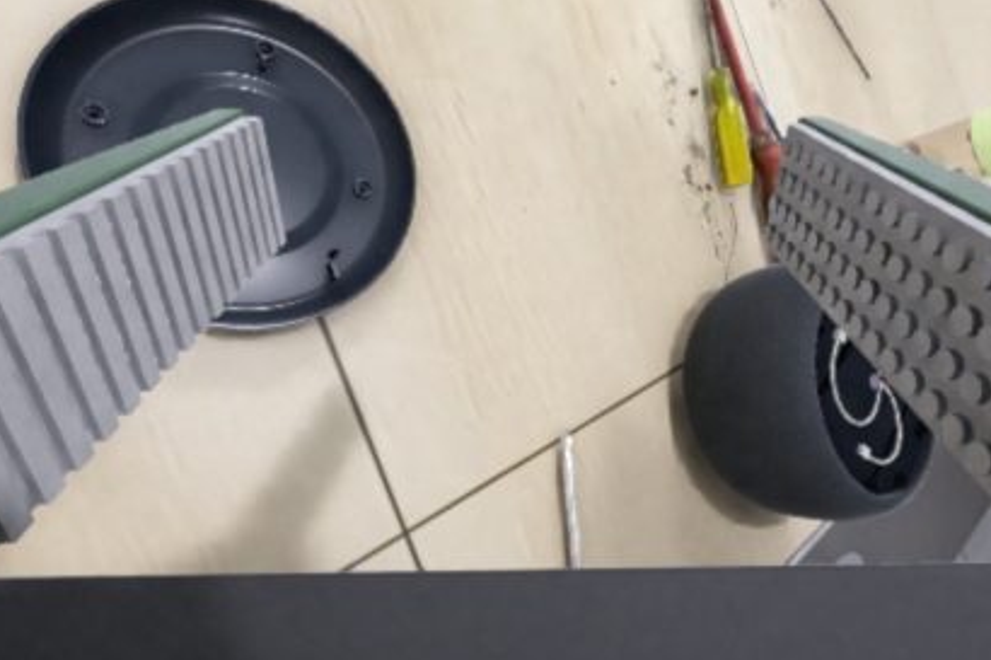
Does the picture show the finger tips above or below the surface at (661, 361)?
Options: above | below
above
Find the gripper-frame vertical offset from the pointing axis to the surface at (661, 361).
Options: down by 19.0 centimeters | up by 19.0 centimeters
down by 19.0 centimeters
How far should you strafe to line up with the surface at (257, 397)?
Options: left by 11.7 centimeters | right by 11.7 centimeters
left by 11.7 centimeters
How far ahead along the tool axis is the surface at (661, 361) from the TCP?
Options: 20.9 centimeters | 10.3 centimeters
20.9 centimeters
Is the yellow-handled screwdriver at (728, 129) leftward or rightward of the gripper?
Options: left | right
right
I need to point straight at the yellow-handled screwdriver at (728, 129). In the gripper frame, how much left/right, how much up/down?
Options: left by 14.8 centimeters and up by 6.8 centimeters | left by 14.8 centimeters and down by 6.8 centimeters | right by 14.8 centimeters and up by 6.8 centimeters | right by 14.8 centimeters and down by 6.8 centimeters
right by 14.8 centimeters and down by 6.8 centimeters
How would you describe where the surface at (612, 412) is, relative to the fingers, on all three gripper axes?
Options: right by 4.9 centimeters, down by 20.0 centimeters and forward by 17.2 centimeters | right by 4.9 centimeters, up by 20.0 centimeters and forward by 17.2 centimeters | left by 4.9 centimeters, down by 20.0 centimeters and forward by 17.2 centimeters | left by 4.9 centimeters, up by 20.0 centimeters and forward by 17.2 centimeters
right by 4.9 centimeters, down by 20.0 centimeters and forward by 17.2 centimeters
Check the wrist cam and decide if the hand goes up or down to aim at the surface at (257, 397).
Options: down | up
down
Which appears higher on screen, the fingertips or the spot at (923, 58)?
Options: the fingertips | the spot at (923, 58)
the spot at (923, 58)
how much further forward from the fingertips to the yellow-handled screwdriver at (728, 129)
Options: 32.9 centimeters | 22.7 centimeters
32.9 centimeters
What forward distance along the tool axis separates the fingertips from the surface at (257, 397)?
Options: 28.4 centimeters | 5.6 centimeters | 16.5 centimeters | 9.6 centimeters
9.6 centimeters
